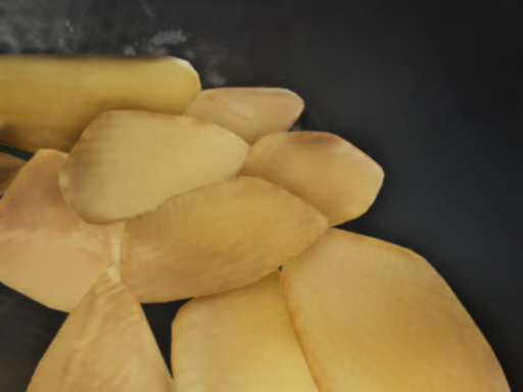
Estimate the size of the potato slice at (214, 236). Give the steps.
Real span ≈ 5.9 cm
Edge pixels: (119, 261), (318, 211)
Span in pixels = √((318 − 119)² + (261 − 211)²) = 205 px
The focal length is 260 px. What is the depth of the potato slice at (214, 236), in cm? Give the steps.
Depth = focal length × real span ÷ span in pixels = 260 × 5.9 ÷ 205 = 7.5 cm
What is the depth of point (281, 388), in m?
0.061
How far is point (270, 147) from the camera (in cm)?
8.2
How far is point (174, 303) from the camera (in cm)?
7.9
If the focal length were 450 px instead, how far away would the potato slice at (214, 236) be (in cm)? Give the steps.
Depth = focal length × real span ÷ span in pixels = 450 × 5.9 ÷ 205 = 13.0 cm
